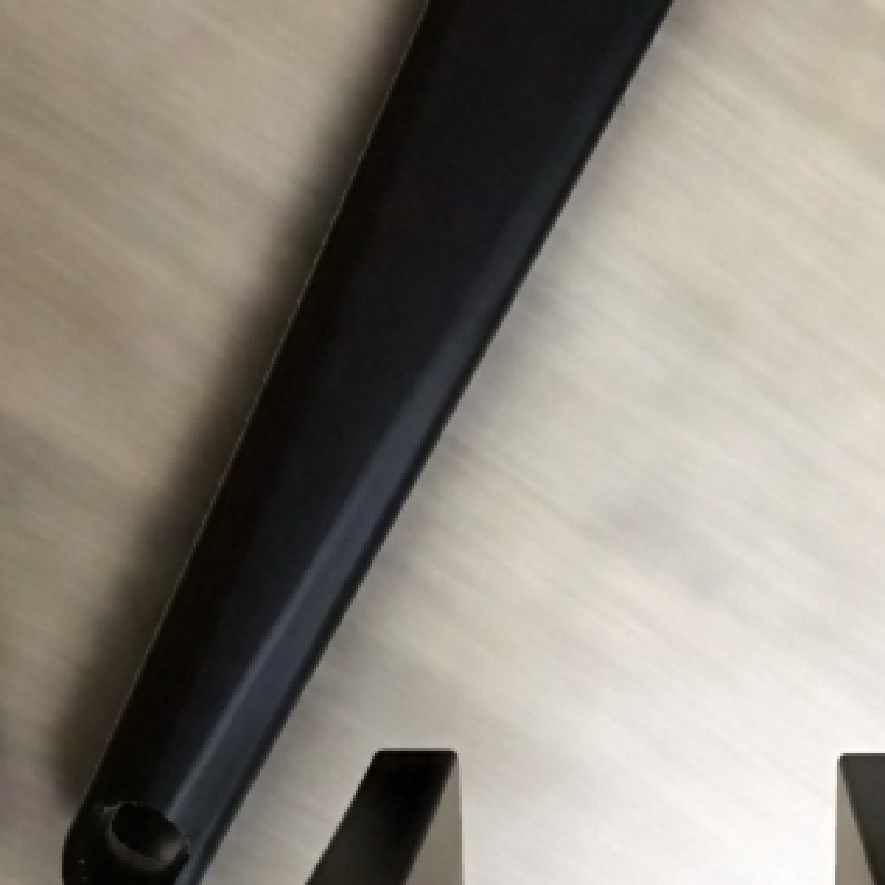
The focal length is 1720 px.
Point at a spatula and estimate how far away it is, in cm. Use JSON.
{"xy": [483, 183], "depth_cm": 23.0}
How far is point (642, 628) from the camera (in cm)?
26.2
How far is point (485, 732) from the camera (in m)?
0.266
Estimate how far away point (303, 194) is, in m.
0.243
